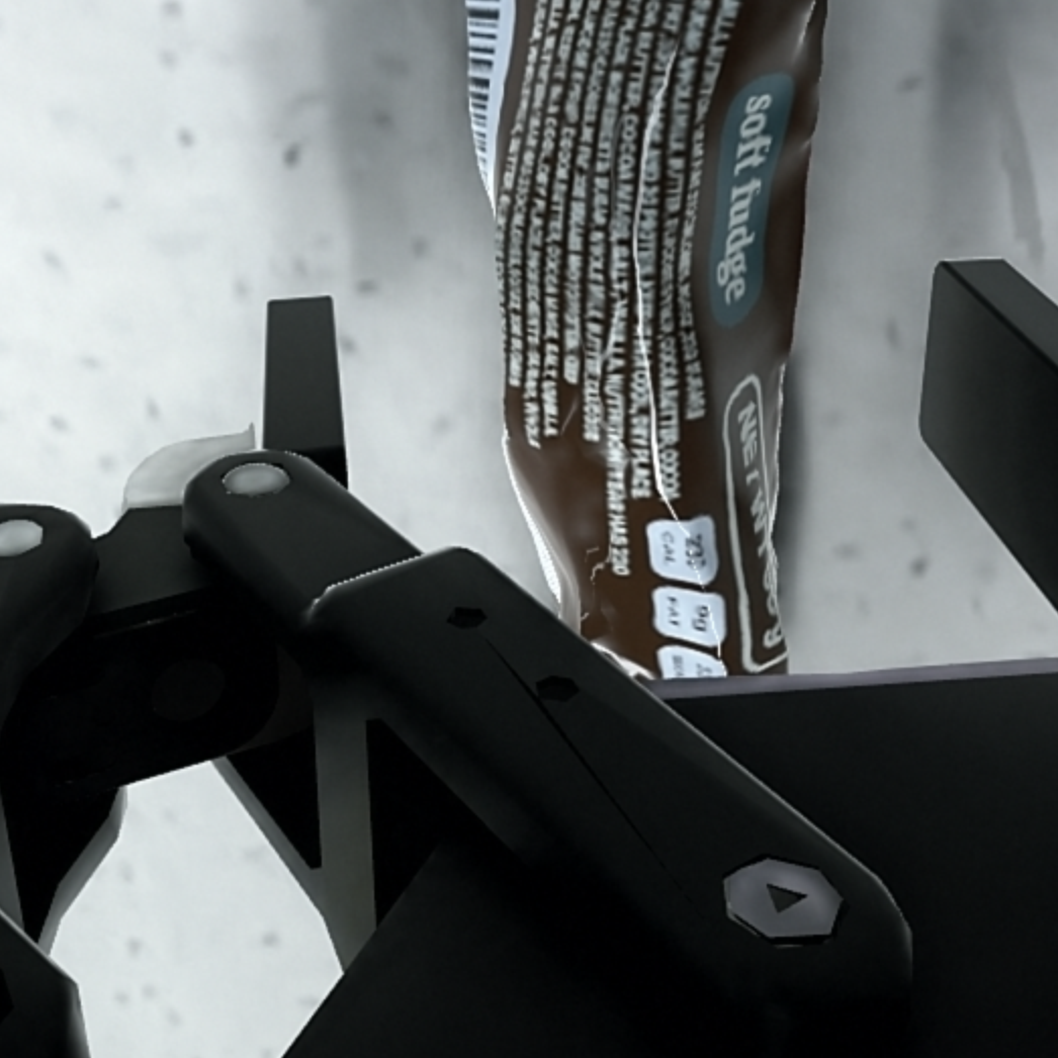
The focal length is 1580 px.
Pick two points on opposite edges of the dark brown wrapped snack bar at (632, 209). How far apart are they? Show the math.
Real span ≈ 3.5 cm
Endpoints: (491, 204), (804, 216)
Apparent span = sqrt((804 - 491)^2 + (216 - 204)^2) = 313 px
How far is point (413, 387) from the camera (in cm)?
19.9
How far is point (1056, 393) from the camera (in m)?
0.14
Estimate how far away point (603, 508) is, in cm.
17.3
